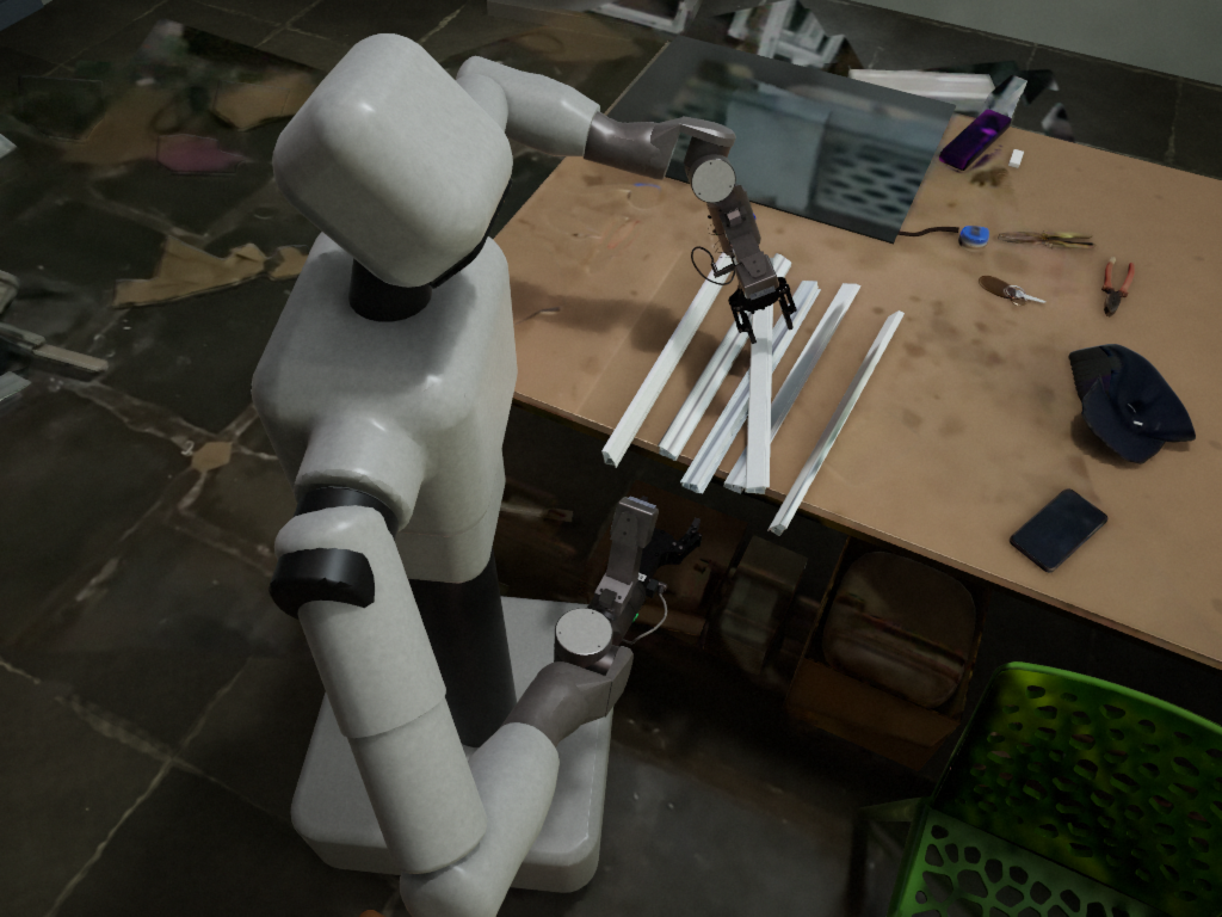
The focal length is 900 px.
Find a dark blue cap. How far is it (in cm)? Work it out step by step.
Location: (1133, 385)
Endpoints: (1100, 345), (1155, 454)
Size in the image = √((1155 - 1100)² + (454 - 345)²) = 122 px
Actual size ≈ 18.5 cm
Depth = focal length · actual size / size in the image = 900 · 18.5 / 122 = 136.5 cm
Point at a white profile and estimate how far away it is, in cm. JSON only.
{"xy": [763, 343], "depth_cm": 143.3}
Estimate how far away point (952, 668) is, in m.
1.656
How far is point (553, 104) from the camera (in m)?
1.183
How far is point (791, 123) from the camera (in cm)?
187.2
